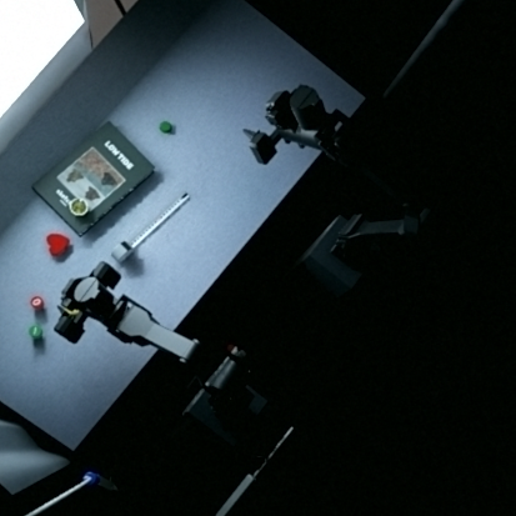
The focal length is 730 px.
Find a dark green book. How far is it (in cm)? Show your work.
Location: (106, 155)
Edge pixels: (55, 212), (132, 144)
Size in the image = √((132 − 55)² + (212 − 144)²) = 103 px
Physical size ≈ 25.2 cm
Distance from the camera = focal length × physical size / size in the image = 730 × 25.2 / 103 = 178.6 cm
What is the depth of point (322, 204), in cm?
268.6
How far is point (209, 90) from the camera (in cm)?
187.8
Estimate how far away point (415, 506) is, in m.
2.559
